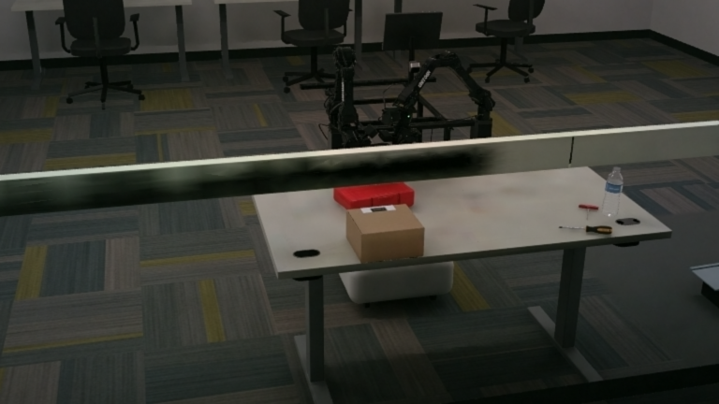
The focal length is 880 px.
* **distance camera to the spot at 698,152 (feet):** 10.7
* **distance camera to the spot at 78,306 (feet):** 14.1
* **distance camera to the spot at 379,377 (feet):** 12.4
